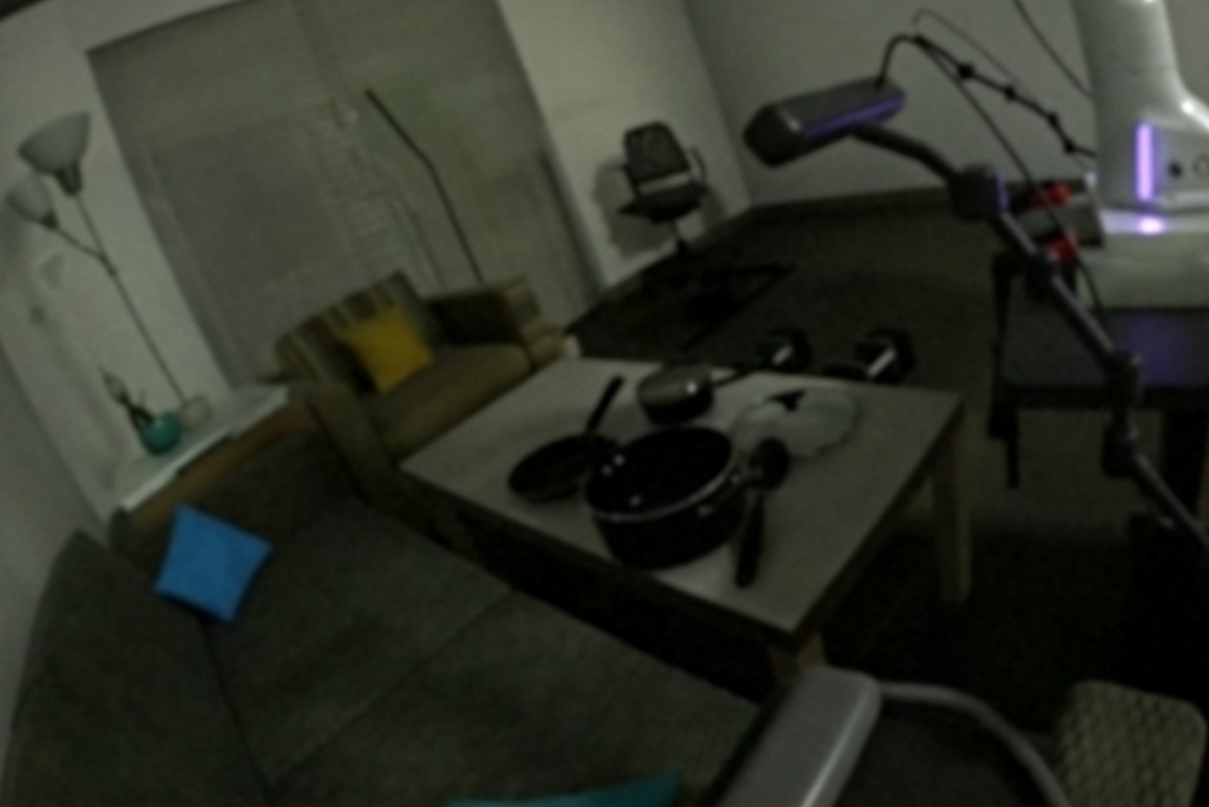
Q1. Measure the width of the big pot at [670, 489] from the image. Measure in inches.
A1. 8.3 inches.

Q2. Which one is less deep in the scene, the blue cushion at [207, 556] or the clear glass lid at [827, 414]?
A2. The clear glass lid.

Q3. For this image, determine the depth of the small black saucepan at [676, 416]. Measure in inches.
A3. 47.0 inches.

